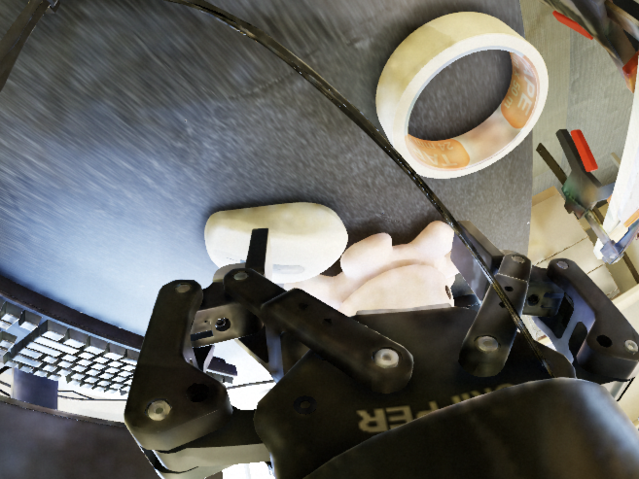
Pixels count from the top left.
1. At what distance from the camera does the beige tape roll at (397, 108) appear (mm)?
Around 148 mm
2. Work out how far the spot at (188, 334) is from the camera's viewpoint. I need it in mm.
Around 91 mm
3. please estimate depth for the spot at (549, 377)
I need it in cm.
Around 7.2 cm
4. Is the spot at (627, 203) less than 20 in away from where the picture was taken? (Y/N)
Y
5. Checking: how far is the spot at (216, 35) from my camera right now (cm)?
Around 12.6 cm
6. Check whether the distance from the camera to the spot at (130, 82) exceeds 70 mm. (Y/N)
Y
